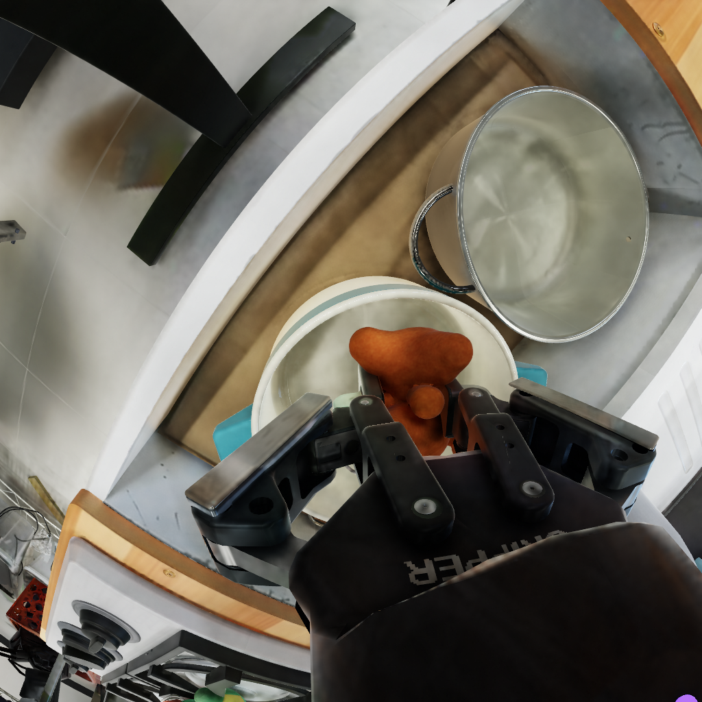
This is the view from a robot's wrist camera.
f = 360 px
Q: Estimate the sideways and vertical offset of the silver metal pot @ 500,183 from the gripper's line of sight. In mm, please. Don't use digits.
A: right by sixty-six millimetres, then up by ninety-nine millimetres
Q: How far forward of the tool tip is the silver metal pot @ 500,183, along the tool axis, in mm? Don't use digits.
A: forty-three millimetres
